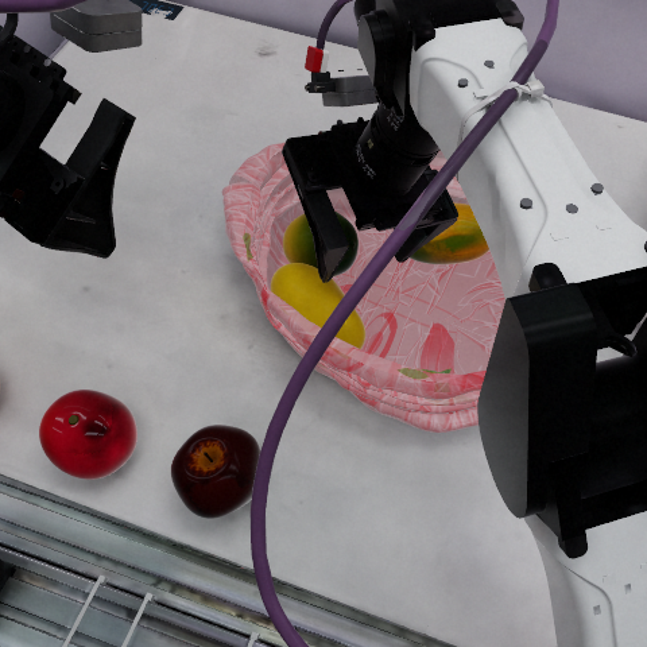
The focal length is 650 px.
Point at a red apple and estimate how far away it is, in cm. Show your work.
Location: (70, 438)
Edges: (55, 400), (121, 466)
Size in pixels = √((121 − 55)² + (466 − 400)²) = 93 px
Actual size ≈ 8.2 cm
Depth = focal length × actual size ÷ size in pixels = 650 × 8.2 ÷ 93 = 57.3 cm
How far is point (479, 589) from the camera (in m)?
0.573
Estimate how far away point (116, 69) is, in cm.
90.2
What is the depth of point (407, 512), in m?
0.605
